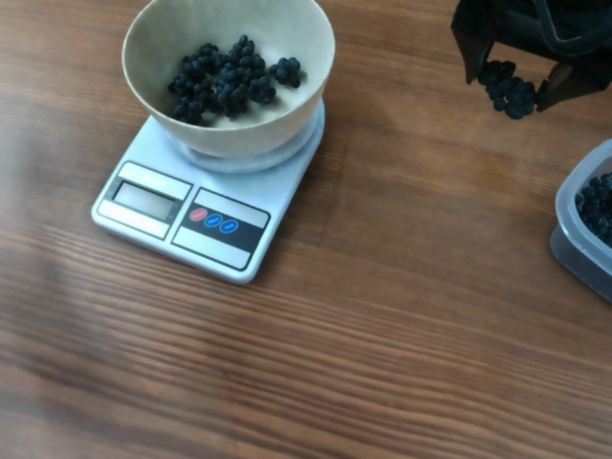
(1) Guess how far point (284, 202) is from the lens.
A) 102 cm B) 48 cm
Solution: B)
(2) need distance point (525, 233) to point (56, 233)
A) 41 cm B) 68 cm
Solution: A)
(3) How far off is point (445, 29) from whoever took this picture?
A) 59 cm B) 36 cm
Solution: A)
